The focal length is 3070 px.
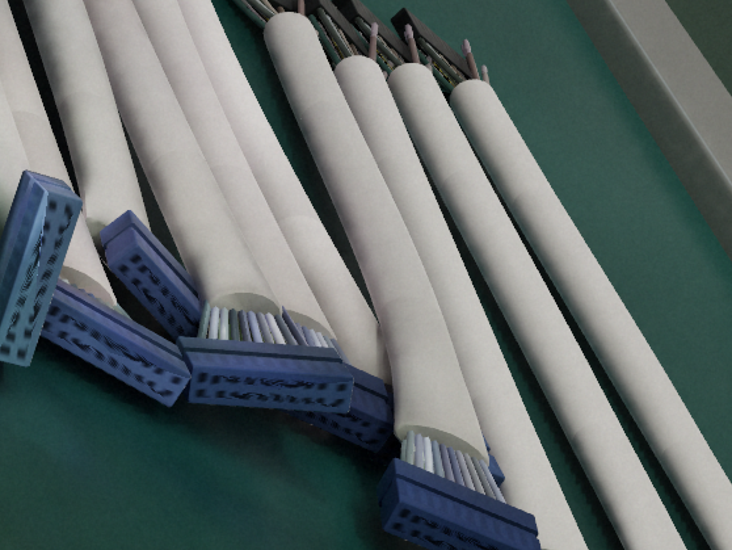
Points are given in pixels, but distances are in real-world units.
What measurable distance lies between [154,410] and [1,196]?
44mm

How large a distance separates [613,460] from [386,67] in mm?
158

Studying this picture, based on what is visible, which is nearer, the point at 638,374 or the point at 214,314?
the point at 214,314

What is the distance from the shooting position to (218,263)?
1.730ft

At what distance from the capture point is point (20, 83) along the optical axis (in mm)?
553

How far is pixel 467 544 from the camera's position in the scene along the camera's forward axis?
1.674 ft

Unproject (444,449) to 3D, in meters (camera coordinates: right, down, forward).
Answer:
(0.013, 0.030, 0.527)

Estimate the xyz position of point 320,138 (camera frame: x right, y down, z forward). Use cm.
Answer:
(-0.9, -2.9, 64.3)

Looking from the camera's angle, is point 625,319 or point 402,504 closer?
point 402,504

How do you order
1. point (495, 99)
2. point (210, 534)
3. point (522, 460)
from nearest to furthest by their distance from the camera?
point (210, 534)
point (522, 460)
point (495, 99)

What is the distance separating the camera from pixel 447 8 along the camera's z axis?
32.86 inches

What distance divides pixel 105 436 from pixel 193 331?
0.042 metres

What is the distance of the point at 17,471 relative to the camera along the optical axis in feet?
1.492

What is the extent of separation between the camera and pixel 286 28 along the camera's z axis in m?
0.690

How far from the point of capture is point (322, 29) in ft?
2.327

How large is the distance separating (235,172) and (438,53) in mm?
181

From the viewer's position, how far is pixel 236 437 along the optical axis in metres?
0.515

